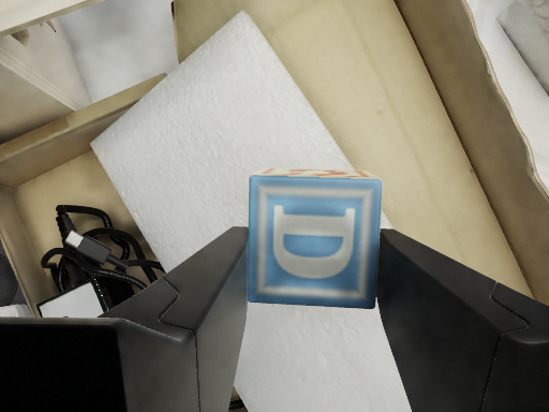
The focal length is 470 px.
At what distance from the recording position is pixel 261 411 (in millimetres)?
243

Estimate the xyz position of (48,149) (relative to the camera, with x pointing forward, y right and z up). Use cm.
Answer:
(26.9, -12.9, 3.2)

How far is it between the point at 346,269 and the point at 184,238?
16.1cm

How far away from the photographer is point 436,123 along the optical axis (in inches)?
8.72

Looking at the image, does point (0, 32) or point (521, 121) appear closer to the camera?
point (0, 32)

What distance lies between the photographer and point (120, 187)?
26.2 centimetres

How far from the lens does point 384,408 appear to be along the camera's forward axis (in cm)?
22.5

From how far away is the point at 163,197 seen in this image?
0.254m

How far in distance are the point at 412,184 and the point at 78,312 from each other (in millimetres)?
188

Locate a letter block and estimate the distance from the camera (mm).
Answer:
(297, 256), 104 mm

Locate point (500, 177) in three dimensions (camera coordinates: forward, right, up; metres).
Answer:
(0.203, 0.097, 0.012)

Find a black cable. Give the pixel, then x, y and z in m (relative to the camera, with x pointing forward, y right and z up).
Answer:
[78, 243], at (0.249, -0.103, -0.020)

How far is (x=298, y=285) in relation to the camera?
0.105 m

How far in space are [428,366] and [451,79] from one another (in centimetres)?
15.8

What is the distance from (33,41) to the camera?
234 millimetres

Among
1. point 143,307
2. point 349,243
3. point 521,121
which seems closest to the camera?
point 143,307

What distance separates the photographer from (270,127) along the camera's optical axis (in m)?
0.232

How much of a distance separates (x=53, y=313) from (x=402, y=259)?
0.754 ft

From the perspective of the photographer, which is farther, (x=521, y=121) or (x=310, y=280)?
(x=521, y=121)
